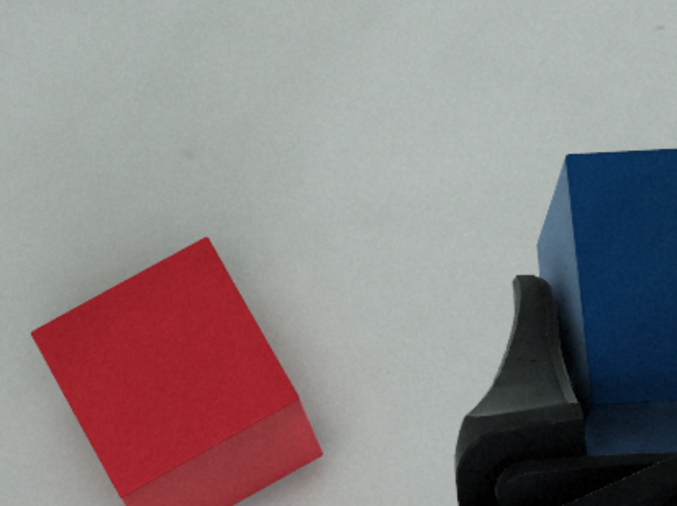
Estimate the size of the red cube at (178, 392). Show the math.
Real size: about 5.0 cm
Opposite edges: (90, 442), (268, 342)
Apparent size = sqrt((268 - 90)^2 + (442 - 342)^2) = 204 px
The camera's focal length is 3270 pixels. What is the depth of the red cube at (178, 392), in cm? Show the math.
Distance from the camera = focal length * real size / apparent size = 3270 * 5.0 / 204 = 80.1 cm
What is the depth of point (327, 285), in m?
0.87
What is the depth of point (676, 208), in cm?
61.5
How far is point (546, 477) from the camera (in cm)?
56.8
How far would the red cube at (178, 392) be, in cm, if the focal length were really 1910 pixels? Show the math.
Distance from the camera = focal length * real size / apparent size = 1910 * 5.0 / 204 = 46.8 cm
